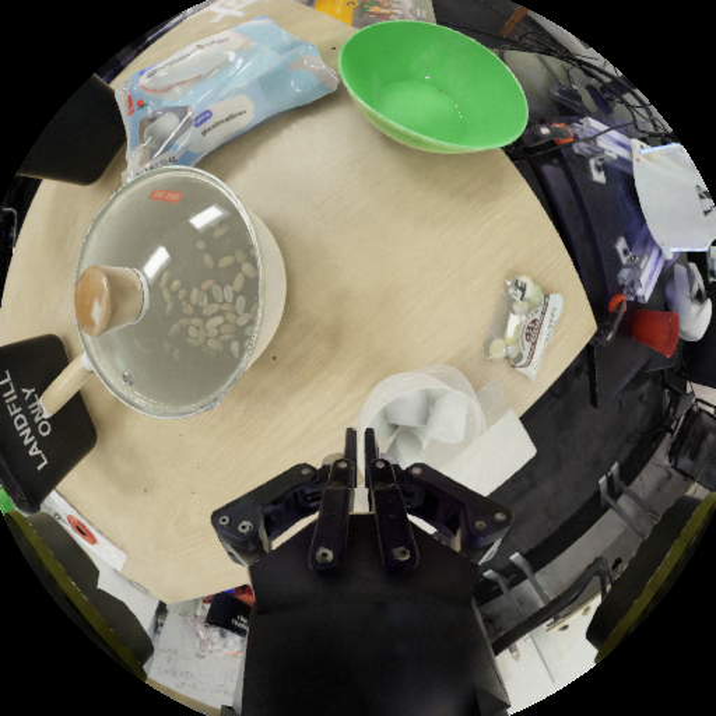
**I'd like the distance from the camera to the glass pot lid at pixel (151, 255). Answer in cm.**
About 11.0 cm.

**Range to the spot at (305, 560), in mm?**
About 74 mm from the camera.

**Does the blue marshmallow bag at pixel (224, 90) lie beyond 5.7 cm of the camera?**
Yes

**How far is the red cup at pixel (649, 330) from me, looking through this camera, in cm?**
I'd estimate 24.4 cm.

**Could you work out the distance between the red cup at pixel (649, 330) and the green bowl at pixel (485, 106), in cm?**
Around 40.9 cm, point to point.

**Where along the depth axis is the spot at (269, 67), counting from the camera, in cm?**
It's about 11.2 cm away.

